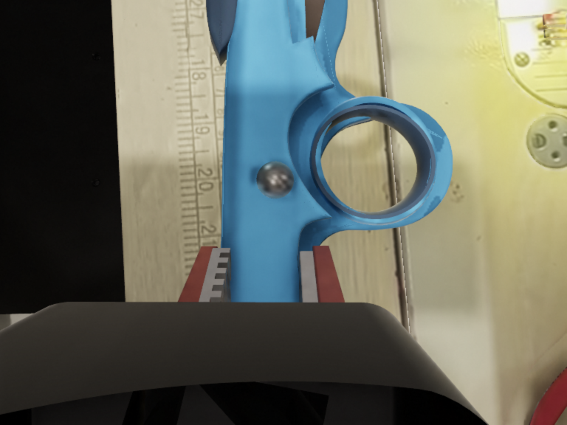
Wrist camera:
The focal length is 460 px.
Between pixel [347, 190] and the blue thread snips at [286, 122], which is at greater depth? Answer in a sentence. Pixel [347, 190] sits farther back.
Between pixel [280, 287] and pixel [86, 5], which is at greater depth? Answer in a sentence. Pixel [86, 5] sits farther back.
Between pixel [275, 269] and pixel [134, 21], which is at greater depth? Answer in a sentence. Pixel [134, 21] sits farther back.
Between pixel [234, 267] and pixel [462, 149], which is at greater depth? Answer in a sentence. Pixel [462, 149] sits farther back.
